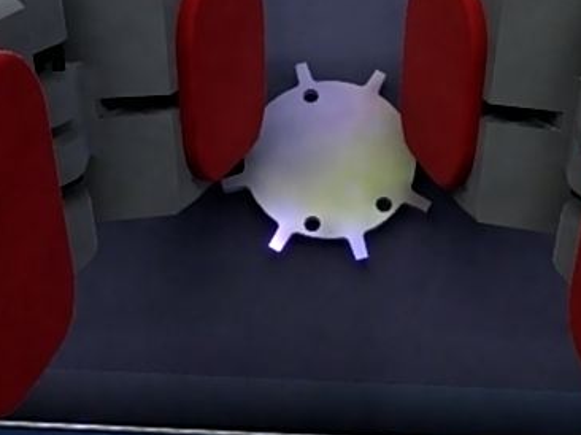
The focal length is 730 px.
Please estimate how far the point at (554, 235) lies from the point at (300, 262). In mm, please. ~51 mm
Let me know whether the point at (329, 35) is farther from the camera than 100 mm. yes
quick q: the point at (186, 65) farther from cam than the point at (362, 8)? no
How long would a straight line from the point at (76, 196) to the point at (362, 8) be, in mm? Roughly 87 mm in a straight line.
